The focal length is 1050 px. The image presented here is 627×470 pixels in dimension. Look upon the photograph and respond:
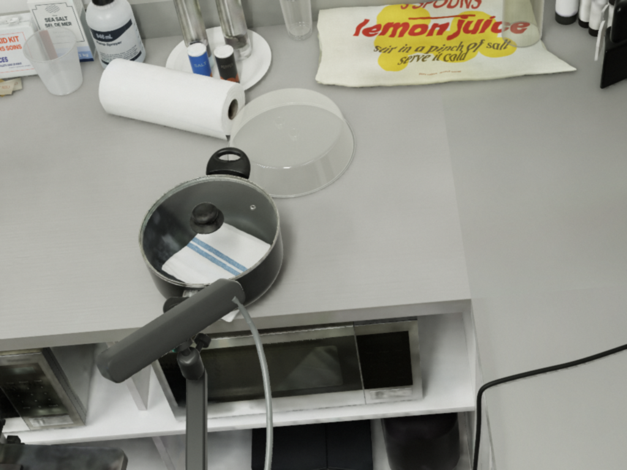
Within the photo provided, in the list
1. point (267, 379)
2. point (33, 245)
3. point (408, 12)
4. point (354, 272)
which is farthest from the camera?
point (408, 12)

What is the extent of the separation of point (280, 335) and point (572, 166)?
63.0 centimetres

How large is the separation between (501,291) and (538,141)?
0.365m

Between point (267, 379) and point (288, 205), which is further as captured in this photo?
point (288, 205)

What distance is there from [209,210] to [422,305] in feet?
1.320

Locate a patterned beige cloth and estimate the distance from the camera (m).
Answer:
[376, 56], 2.203 m

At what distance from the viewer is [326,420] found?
2172 mm

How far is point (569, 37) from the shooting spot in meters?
2.195

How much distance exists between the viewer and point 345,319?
6.060 feet

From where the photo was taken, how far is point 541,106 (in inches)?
81.84

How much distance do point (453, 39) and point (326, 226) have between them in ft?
1.790

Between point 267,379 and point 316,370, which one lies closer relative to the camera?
point 267,379

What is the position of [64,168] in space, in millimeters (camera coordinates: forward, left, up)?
(2119, 501, 134)

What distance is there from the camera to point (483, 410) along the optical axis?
7.060 ft

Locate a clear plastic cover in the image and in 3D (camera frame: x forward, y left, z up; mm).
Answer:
(278, 122), at (2044, 67, 219)

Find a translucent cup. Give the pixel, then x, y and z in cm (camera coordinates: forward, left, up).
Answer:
(60,67), at (219.0, 52.5, 34.8)

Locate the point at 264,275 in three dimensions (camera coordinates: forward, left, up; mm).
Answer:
(1793, 83, -68)

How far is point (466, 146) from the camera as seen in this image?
2.033m

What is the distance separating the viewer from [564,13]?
86.36 inches

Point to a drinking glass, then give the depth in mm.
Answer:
[300, 19], 2235 mm

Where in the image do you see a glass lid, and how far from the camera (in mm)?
(217, 232), 1779 mm

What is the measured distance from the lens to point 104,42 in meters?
2.215

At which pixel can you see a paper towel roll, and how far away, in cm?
[117, 90], 212.5 cm
